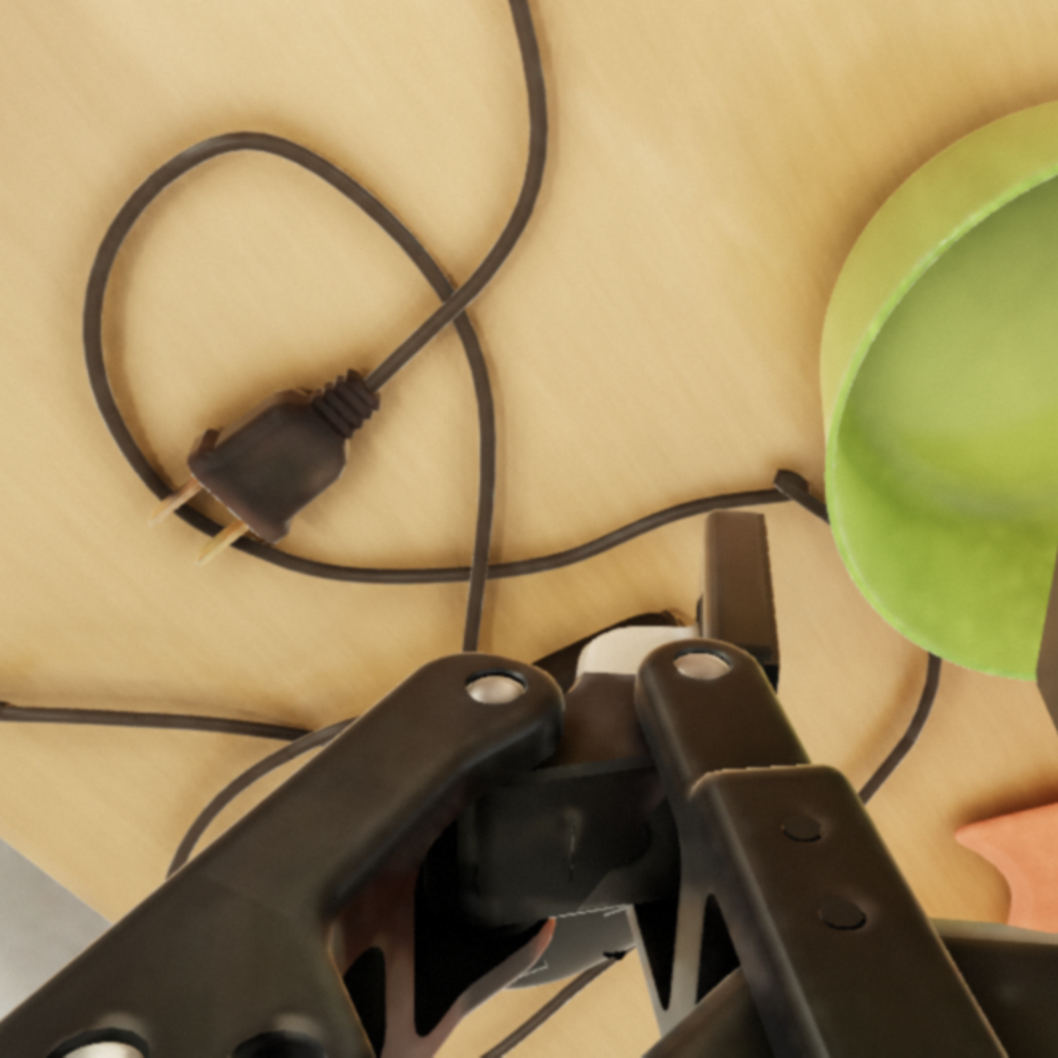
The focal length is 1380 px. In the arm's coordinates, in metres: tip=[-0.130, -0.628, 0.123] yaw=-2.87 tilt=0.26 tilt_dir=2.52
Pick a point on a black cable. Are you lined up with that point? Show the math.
Black cable: at (267, 482)
Spot straight below the gripper: (740, 217)
Error right in the picture ≈ -0.093 m
Error up in the picture ≈ -0.049 m
Picture right, in the arm's axes = (cos(yaw), sin(yaw)) = (cos(-2.87), sin(-2.87)) = (-0.963, -0.268)
Picture up, in the arm's axes = (-sin(yaw), cos(yaw)) = (0.268, -0.963)
Move = error right × picture right + error up × picture up = -0.093 × (-0.963, -0.268) + (-0.049) × (0.268, -0.963) = (0.076, 0.072) m
New position = tip + move = (-0.130, -0.628) + (0.076, 0.072) = (-0.054, -0.556) m
Length of the move = √(0.076² + 0.072²) = 0.105 m
Lined up (within 0.02 m)? 0.105 ≥ 0.02, so no
